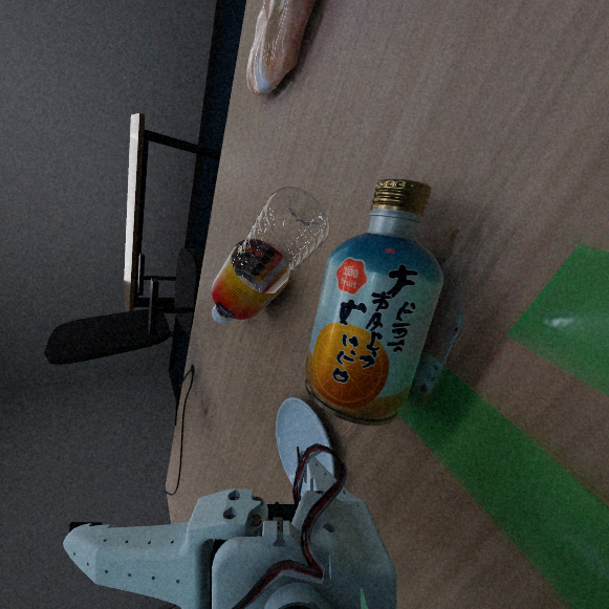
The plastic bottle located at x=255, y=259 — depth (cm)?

Close to 24.0 cm.

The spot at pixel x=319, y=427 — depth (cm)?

Close to 25.7 cm.

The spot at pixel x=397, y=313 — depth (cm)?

Close to 14.1 cm.

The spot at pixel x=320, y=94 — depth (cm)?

Close to 25.5 cm.

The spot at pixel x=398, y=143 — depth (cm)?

Close to 19.3 cm.

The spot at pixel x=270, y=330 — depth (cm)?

Close to 33.4 cm.

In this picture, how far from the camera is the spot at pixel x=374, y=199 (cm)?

It's roughly 15.4 cm from the lens.

